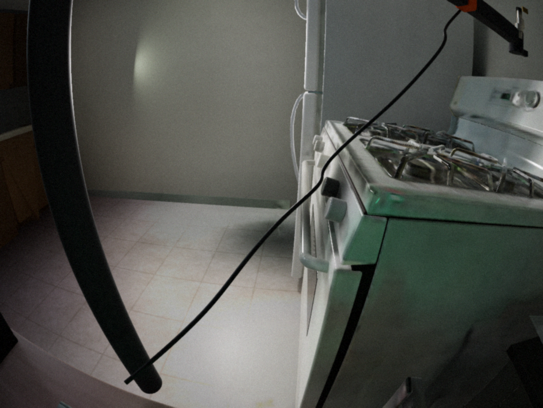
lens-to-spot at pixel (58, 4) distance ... 8.4 centimetres
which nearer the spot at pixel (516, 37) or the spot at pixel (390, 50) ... The spot at pixel (516, 37)
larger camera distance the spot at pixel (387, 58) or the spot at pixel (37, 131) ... The spot at pixel (387, 58)
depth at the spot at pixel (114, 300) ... 17.1 centimetres
